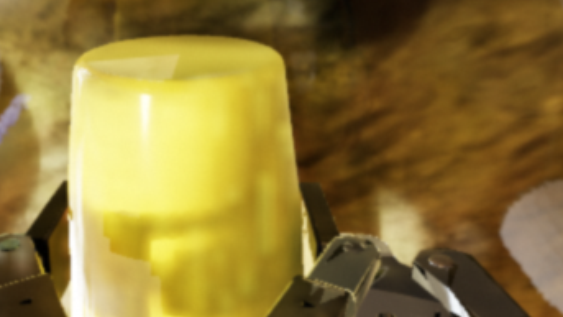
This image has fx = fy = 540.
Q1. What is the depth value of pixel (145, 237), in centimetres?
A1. 12.9 cm

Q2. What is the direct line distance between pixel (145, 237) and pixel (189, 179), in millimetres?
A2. 18 mm

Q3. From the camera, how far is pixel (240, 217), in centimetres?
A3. 13.3 cm

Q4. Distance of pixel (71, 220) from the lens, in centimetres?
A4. 14.5 cm

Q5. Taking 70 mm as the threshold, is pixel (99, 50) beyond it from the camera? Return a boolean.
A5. true

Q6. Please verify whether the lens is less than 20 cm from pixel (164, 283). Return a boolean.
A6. true

